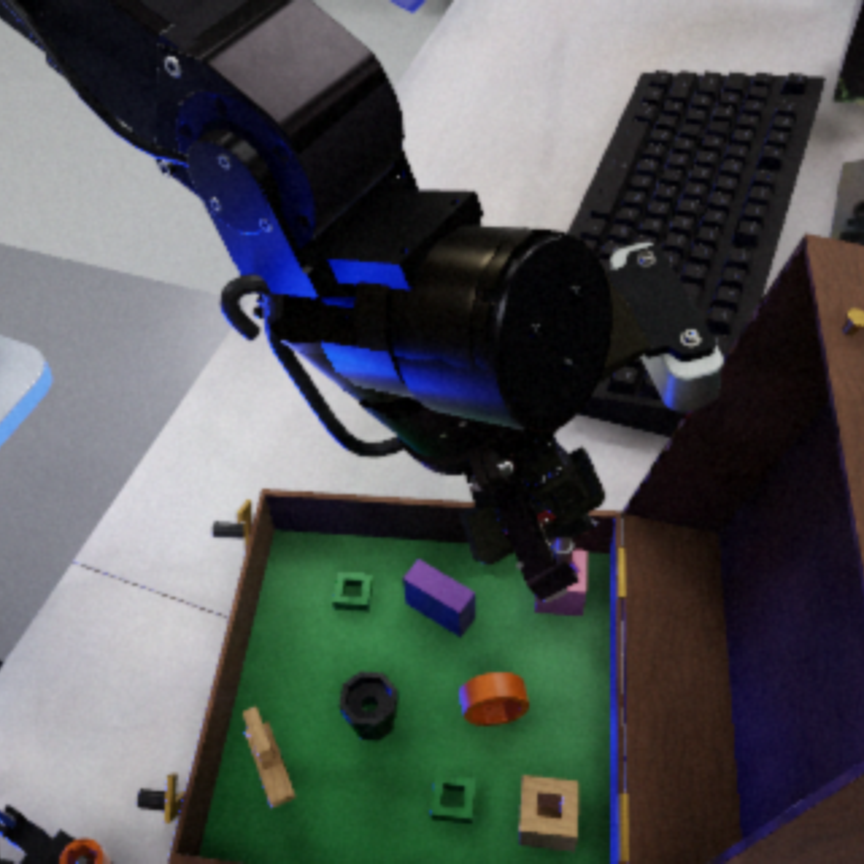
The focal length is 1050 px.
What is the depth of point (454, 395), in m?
0.331
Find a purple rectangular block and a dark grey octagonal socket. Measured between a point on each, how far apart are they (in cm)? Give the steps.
Purple rectangular block: pixel (452, 595), depth ≈ 55.5 cm
Dark grey octagonal socket: pixel (355, 687), depth ≈ 53.5 cm
Gap across the image ≈ 6.8 cm
Depth gap = 55.5 - 53.5 = 2.0 cm
Total distance = sqrt(gap across the image^2 + depth gap^2) = sqrt(6.8^2 + 2.0^2) = 7.1 cm
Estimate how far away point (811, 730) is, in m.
0.425
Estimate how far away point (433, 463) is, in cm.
42.9
